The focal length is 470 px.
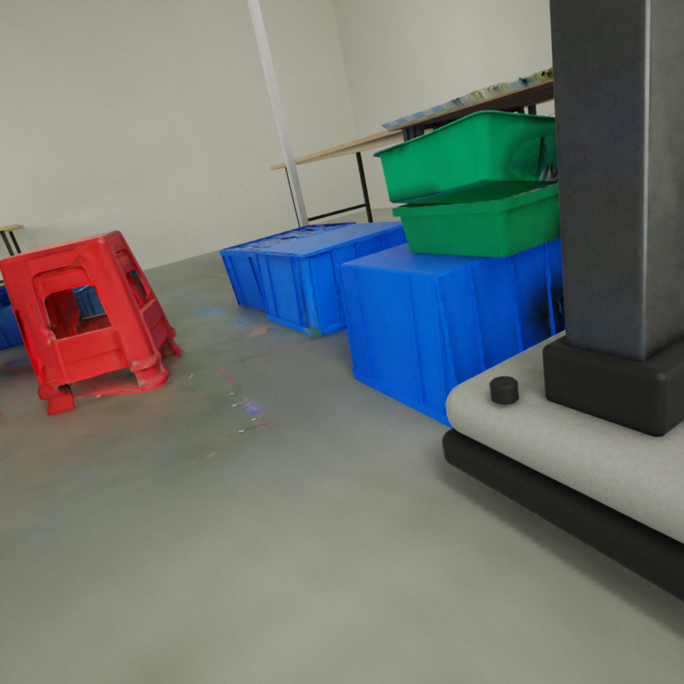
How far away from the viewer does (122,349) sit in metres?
1.618

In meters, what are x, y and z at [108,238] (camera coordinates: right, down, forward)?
(-0.782, -0.346, 1.578)

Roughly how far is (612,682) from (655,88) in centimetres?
61.3

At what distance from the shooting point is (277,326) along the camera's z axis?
2.045 metres

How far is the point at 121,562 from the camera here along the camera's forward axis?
84.4cm

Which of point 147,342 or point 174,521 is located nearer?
point 174,521

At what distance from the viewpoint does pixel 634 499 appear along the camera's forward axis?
0.521m

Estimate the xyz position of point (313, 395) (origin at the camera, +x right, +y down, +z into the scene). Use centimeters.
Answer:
(-8.0, 15.1, 132.1)

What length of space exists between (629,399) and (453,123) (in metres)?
0.593

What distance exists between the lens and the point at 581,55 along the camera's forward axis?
19.26 inches

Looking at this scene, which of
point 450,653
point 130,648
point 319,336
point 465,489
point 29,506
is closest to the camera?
point 450,653

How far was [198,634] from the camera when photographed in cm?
66.9

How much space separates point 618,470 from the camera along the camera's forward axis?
0.536 m

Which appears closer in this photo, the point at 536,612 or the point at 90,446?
the point at 536,612

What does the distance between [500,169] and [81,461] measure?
122.5cm

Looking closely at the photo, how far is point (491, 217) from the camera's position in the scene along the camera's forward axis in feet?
3.016

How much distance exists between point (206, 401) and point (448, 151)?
0.980 meters
